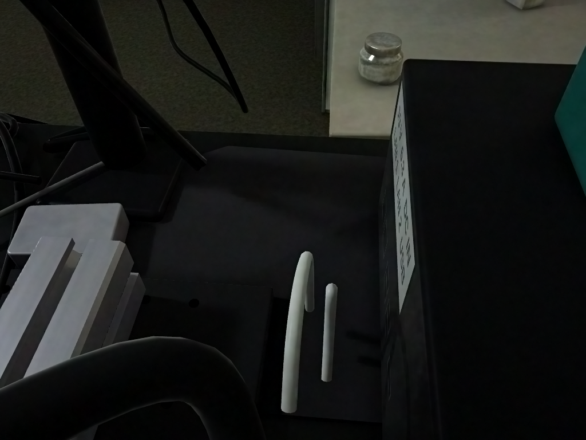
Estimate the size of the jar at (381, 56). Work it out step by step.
True span ≈ 9.5 cm
Opposite edges: (378, 84), (384, 32)
Span in the image = sqrt((384 - 378)^2 + (84 - 32)^2) = 52 px
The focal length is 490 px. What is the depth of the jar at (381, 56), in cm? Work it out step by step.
Distance from the camera = focal length * true span / span in the image = 490 * 9.5 / 52 = 89.5 cm
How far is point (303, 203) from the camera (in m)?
0.300
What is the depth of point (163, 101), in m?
1.644
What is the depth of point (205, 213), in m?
0.296
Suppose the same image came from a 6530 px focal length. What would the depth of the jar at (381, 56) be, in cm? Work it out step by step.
Distance from the camera = focal length * true span / span in the image = 6530 * 9.5 / 52 = 1193.0 cm
